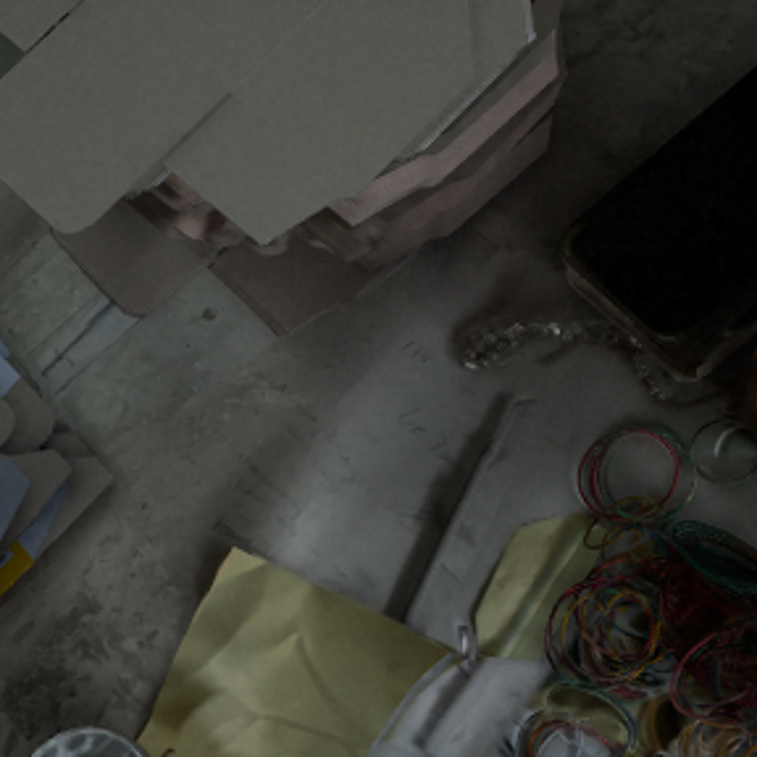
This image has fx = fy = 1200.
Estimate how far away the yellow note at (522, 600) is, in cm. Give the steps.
Actual size ≈ 8.1 cm
Opposite edges: (490, 656), (574, 512)
Apparent size = sqrt((574 - 490)^2 + (656 - 512)^2) = 167 px
Distance from the camera = focal length * actual size / apparent size = 1200 * 8.1 / 167 = 58.2 cm
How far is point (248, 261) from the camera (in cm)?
68.2
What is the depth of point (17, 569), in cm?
63.2
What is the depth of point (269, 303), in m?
0.67
